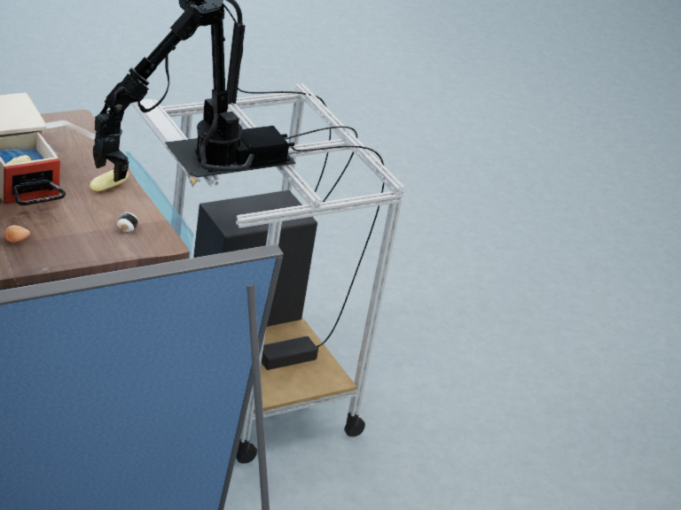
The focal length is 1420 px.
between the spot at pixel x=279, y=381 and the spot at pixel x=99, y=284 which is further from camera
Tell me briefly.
The spot at pixel x=279, y=381 lies farther out.
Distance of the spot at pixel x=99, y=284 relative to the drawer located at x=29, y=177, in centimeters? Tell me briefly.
approx 42 cm
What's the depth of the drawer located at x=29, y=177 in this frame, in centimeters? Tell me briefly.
Estimated at 288 cm.
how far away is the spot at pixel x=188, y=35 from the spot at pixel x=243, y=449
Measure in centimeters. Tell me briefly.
Just about 103 cm.
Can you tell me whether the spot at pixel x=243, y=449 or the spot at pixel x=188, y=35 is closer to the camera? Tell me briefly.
The spot at pixel x=188, y=35 is closest.
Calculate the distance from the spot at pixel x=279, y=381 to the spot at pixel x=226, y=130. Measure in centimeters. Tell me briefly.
They're about 71 cm apart.
